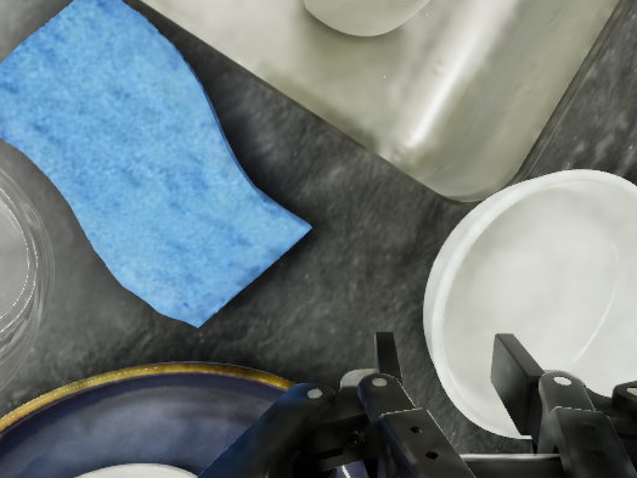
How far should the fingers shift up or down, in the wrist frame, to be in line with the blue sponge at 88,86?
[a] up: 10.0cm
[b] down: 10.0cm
[a] up: 10.0cm
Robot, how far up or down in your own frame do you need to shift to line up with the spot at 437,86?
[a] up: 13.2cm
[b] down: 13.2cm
[a] up: 13.2cm
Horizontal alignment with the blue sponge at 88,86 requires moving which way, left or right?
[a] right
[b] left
[b] left
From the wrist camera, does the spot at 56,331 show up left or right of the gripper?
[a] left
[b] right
[a] left
